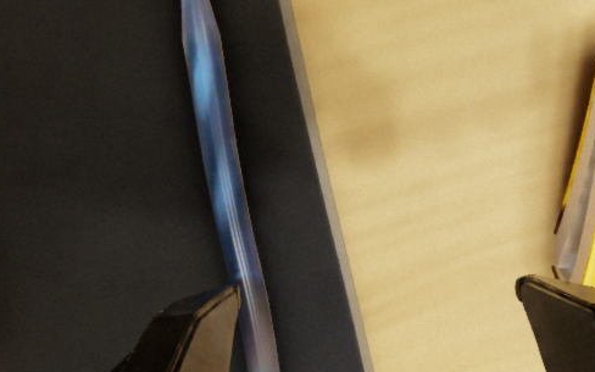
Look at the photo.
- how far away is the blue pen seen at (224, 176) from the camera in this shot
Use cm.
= 14.0
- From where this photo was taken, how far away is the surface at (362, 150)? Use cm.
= 15.5
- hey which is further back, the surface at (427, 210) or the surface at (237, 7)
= surface at (427, 210)
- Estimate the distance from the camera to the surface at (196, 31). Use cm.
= 13.1
